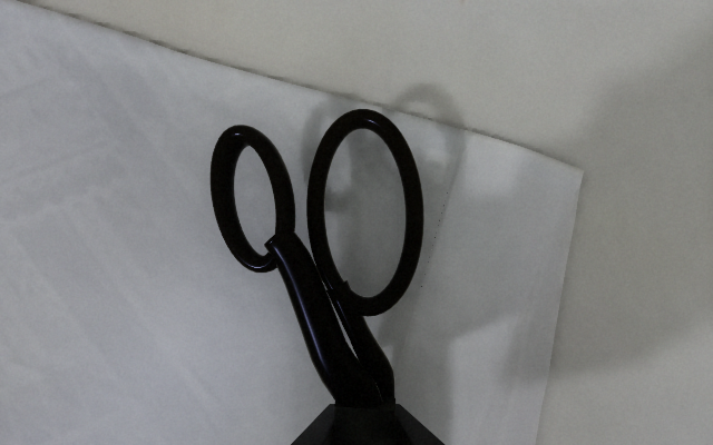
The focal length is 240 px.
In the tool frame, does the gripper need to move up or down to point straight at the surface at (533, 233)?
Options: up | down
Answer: up
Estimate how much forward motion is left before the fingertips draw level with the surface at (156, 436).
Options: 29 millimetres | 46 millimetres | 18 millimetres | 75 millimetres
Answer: 29 millimetres
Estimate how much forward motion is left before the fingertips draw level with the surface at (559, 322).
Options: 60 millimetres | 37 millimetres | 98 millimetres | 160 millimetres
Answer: 37 millimetres
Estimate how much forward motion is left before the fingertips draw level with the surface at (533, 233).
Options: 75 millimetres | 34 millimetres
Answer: 34 millimetres
